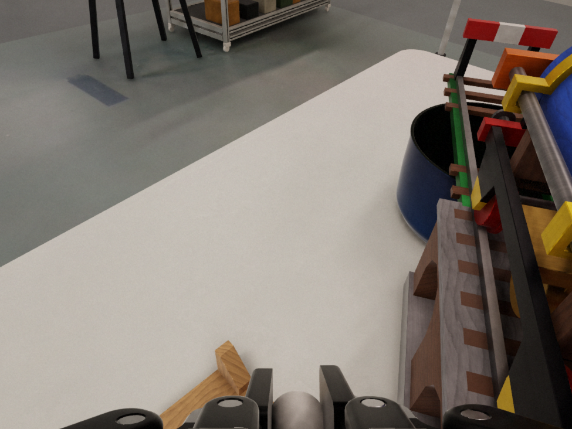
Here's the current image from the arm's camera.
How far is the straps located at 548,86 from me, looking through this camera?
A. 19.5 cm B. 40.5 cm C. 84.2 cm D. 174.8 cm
A
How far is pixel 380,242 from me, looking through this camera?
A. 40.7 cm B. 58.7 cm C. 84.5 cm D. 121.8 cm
A
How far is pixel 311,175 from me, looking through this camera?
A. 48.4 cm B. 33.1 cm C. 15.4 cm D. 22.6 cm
A
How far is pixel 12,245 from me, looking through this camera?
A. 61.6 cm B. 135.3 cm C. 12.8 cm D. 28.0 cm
B
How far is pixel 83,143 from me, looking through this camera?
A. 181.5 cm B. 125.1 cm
A
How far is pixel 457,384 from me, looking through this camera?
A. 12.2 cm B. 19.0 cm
B
